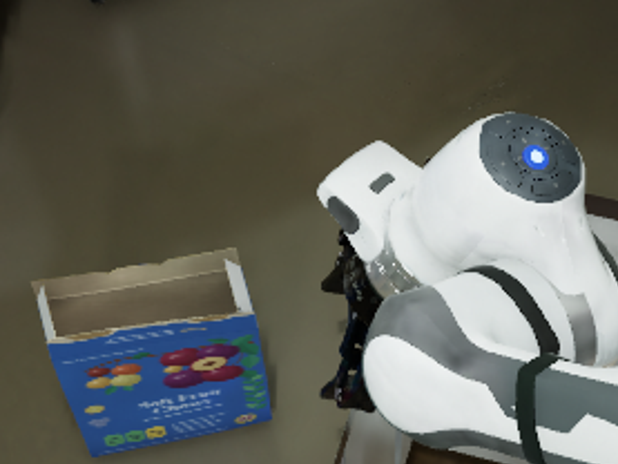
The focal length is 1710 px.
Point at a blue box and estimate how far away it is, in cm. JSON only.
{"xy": [170, 382], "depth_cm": 143.0}
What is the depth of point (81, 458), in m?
1.55
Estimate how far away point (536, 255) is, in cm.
107.9
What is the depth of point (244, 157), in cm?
167.0
